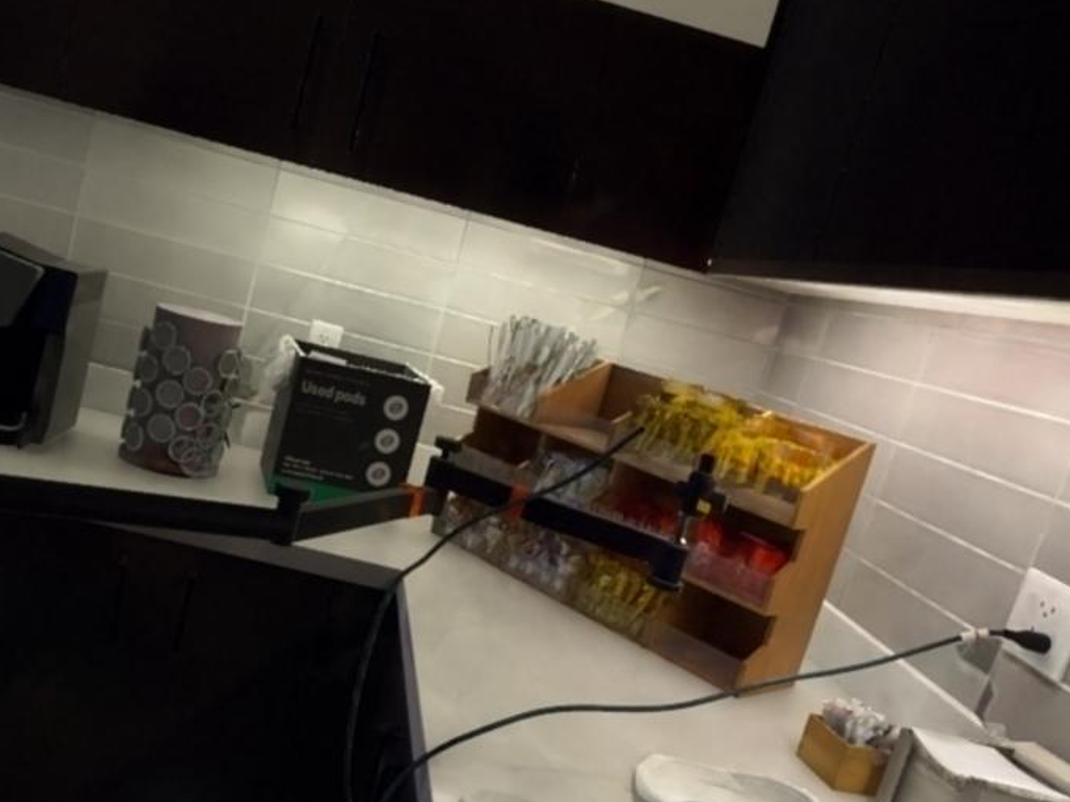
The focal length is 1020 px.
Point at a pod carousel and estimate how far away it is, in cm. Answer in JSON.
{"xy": [193, 341], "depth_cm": 184.2}
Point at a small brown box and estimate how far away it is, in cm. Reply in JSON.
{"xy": [845, 766], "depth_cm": 125.0}
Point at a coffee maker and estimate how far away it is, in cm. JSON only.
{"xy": [0, 292], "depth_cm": 172.8}
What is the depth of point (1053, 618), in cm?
127.7
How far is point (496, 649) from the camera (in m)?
1.435
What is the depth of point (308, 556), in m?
1.672
